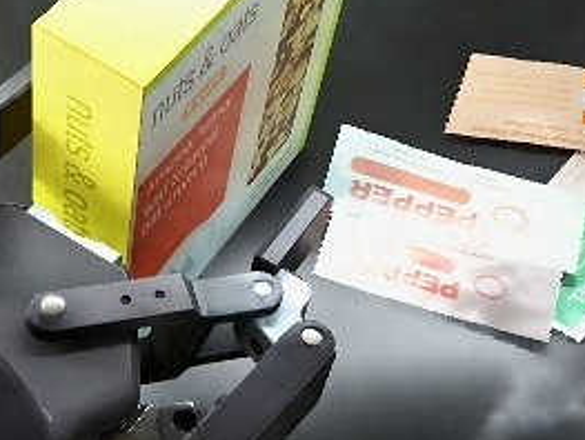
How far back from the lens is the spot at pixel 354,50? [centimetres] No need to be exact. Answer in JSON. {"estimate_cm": 56}
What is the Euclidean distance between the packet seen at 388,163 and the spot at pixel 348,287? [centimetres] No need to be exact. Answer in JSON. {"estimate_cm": 6}
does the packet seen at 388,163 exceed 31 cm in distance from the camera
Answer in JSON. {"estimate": true}
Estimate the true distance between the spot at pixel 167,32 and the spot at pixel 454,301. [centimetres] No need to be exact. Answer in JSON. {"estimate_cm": 20}
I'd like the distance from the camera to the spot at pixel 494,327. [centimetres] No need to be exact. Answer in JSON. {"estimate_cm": 49}
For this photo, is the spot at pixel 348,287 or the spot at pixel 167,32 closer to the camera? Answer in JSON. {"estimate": "spot at pixel 167,32"}
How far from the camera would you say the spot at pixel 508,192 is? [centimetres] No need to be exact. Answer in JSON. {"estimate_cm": 53}
